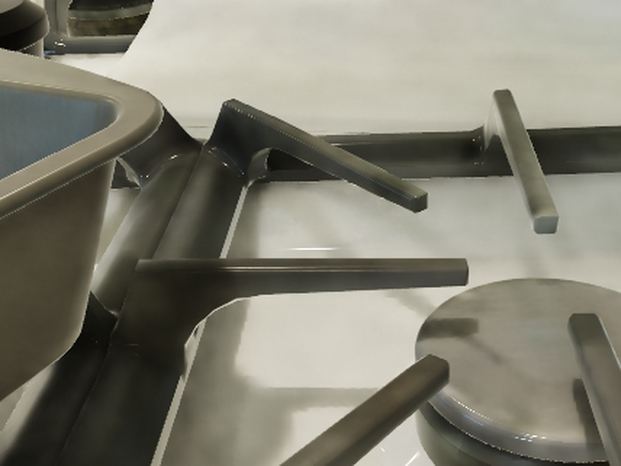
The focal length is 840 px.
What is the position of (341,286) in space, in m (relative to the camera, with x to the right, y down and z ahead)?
(0.007, 0.013, 0.201)

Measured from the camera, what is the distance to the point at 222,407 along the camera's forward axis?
24.5 centimetres

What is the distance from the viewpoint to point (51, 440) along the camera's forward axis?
181 millimetres

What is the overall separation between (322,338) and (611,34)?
0.246 meters

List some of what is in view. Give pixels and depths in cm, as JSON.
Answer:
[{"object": "grate", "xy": [173, 293], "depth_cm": 20.5}]

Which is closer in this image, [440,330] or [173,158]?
[440,330]

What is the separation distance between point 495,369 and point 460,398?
13 millimetres

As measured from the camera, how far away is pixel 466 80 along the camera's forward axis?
39.0 centimetres

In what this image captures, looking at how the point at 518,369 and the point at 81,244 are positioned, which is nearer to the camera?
the point at 81,244

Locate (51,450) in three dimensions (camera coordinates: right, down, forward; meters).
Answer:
(-0.054, 0.046, 0.179)

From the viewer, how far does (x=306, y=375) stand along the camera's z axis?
254mm

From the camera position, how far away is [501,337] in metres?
0.211

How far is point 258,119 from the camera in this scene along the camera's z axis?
28.9 centimetres

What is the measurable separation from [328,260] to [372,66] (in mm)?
230

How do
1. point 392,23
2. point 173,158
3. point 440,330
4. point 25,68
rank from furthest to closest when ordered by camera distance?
point 392,23
point 173,158
point 440,330
point 25,68

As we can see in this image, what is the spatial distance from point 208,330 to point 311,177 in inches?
2.86

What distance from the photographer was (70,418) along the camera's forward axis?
0.617 ft

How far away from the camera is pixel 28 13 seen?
0.393 meters
